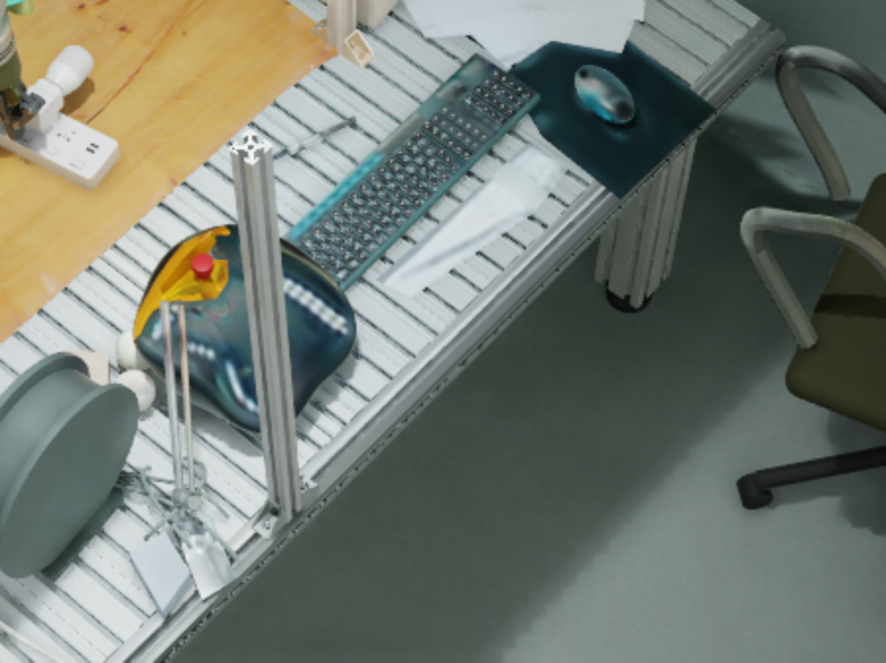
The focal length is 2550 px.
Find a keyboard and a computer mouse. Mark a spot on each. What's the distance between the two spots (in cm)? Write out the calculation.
Keyboard: pixel (471, 107), depth ≈ 348.5 cm
Computer mouse: pixel (595, 81), depth ≈ 348.9 cm
Offset in the image plane ≈ 17.4 cm
Depth offset = 348.9 - 348.5 = 0.4 cm
Straight-line distance = √(offset in the image plane² + depth offset²) = √(17.4² + 0.4²) = 17.4 cm
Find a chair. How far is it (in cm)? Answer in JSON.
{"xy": [829, 370], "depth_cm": 363.7}
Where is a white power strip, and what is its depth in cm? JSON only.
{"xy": [56, 148], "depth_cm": 342.2}
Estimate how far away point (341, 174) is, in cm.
344.7
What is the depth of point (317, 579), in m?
3.945
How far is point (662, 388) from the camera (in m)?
4.138
